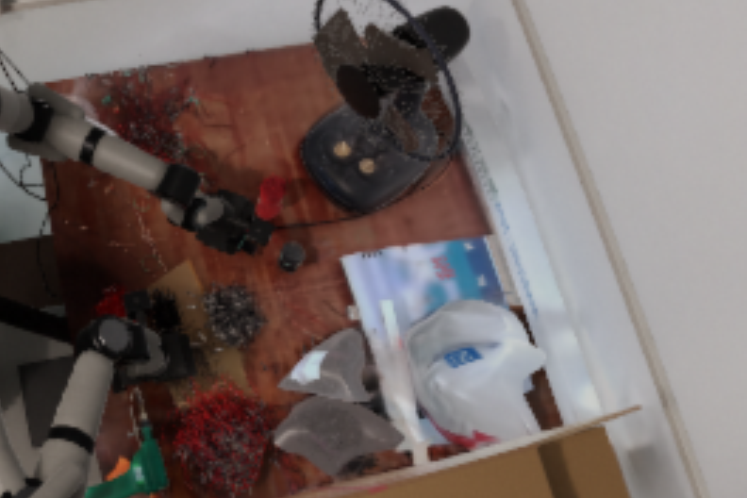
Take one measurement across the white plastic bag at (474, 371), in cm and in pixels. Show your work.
True size ~ 24.4 cm
Opposite edges: (413, 389), (542, 353)
Apparent size = sqrt((542 - 413)**2 + (389 - 353)**2) = 134 px
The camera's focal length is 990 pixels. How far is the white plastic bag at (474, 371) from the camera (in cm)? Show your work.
Distance = focal length * true size / apparent size = 990 * 24.4 / 134 = 180.3 cm
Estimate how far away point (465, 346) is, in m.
1.744
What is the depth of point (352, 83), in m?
1.600
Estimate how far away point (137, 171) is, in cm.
151.5
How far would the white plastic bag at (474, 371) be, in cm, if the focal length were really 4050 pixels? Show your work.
Distance = focal length * true size / apparent size = 4050 * 24.4 / 134 = 737.5 cm
